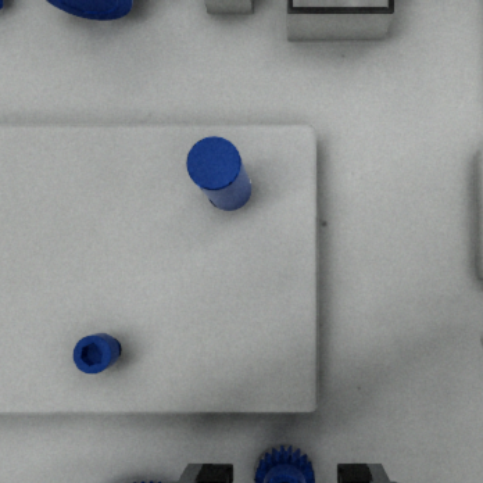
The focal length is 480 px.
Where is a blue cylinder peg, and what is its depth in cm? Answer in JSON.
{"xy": [224, 176], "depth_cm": 14.1}
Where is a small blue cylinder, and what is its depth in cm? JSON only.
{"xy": [107, 347], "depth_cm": 16.0}
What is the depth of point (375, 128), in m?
0.192
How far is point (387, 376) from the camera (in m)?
0.188
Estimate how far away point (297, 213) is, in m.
0.177
